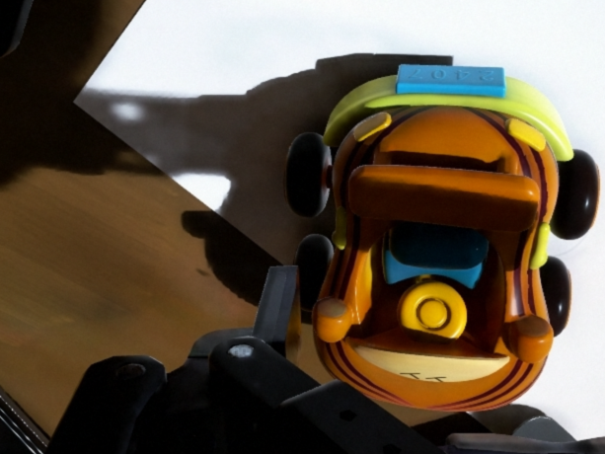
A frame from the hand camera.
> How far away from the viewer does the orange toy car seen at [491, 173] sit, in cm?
16.3 cm.
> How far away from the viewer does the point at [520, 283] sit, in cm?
19.4 cm.
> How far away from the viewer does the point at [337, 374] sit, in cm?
22.2 cm.
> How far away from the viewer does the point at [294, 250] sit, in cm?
26.5 cm.
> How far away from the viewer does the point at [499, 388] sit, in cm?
20.7 cm.
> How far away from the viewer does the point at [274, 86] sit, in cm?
22.5 cm.
